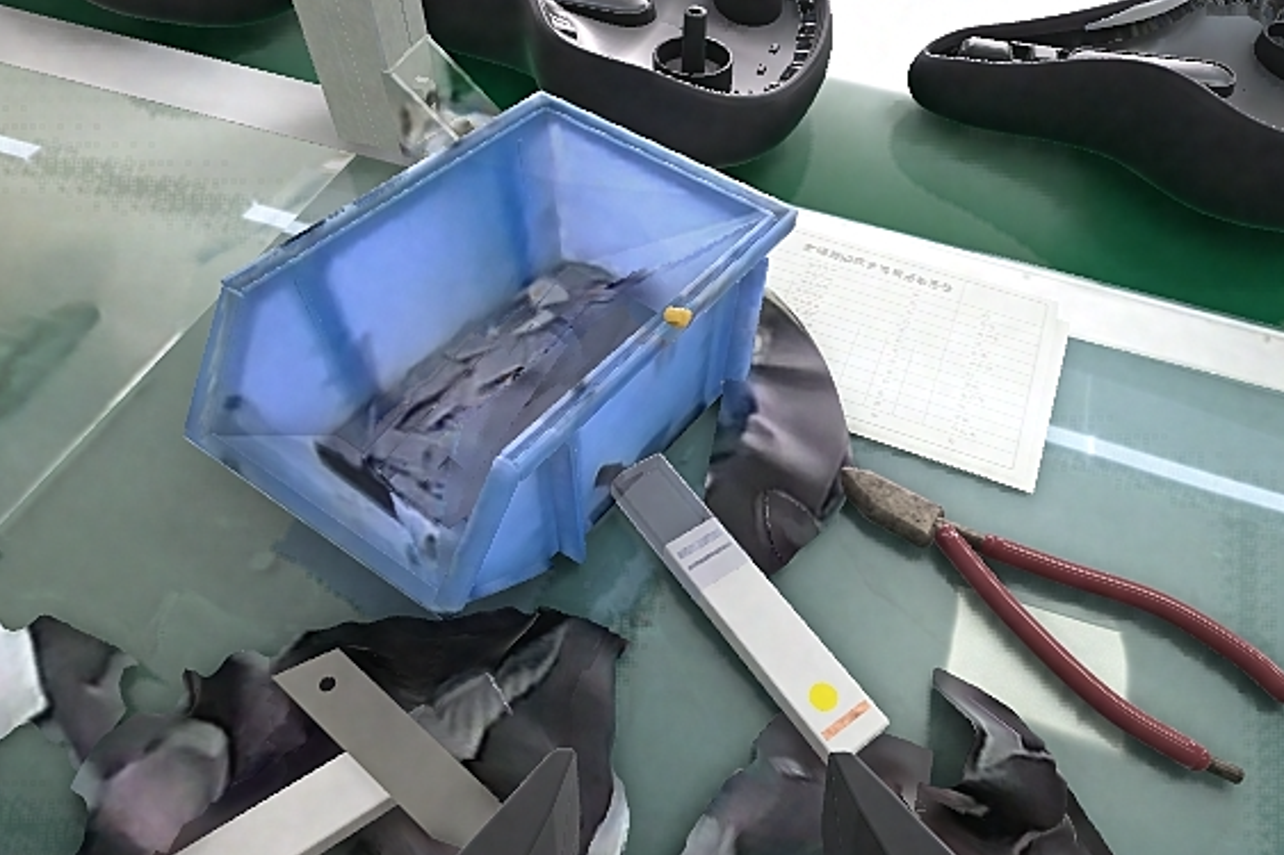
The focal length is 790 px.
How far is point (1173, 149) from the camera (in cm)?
40.0
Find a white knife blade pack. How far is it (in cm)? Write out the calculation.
Position in the image: (644, 484)
Opposite edges: (633, 465), (861, 748)
Apparent size = sqrt((861 - 633)^2 + (748 - 465)^2) = 363 px
Physical size: about 12.3 cm
Distance from the camera = focal length * physical size / apparent size = 790 * 12.3 / 363 = 26.8 cm
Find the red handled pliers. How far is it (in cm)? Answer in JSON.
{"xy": [920, 527], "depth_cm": 28.1}
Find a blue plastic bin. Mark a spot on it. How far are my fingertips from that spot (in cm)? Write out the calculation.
Where the fingertips would meet: at (701, 787), depth: about 10.5 cm
Blue plastic bin: at (356, 324), depth: about 27.3 cm
Ahead = object depth - fingertip depth = 27.3 - 10.5 = 16.8 cm
Right of the fingertips: about -11.9 cm
Down from the fingertips: about -10.1 cm
Total distance = sqrt(ahead^2 + right^2 + down^2) = sqrt(16.8^2 + (-11.9)^2 + (-10.1)^2) = 22.9 cm
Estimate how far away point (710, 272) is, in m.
0.252
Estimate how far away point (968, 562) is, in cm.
27.5
